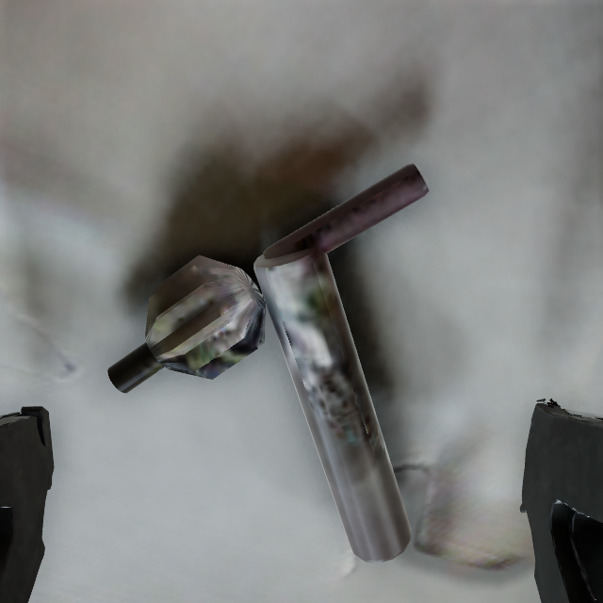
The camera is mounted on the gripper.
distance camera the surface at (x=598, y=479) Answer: 6.9 centimetres
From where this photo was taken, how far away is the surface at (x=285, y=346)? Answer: 8.7 centimetres
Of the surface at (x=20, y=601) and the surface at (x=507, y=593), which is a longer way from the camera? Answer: the surface at (x=507, y=593)
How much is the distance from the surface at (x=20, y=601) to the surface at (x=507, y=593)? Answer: 7.2 centimetres
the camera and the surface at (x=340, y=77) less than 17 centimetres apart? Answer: yes
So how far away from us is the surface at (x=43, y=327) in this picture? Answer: 9.5 centimetres
